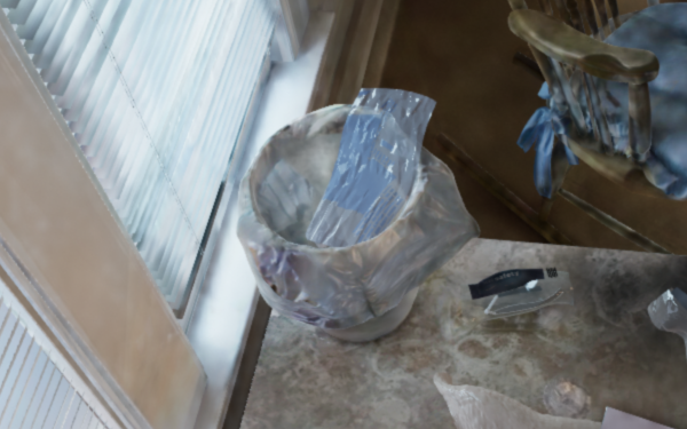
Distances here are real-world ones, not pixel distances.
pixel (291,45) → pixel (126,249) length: 0.70 metres
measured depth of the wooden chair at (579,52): 1.49 metres
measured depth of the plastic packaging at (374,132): 1.21 metres
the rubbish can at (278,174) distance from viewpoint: 1.29 metres
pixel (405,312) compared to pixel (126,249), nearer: pixel (126,249)
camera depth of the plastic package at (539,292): 1.33 metres
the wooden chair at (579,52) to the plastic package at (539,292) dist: 0.39 metres
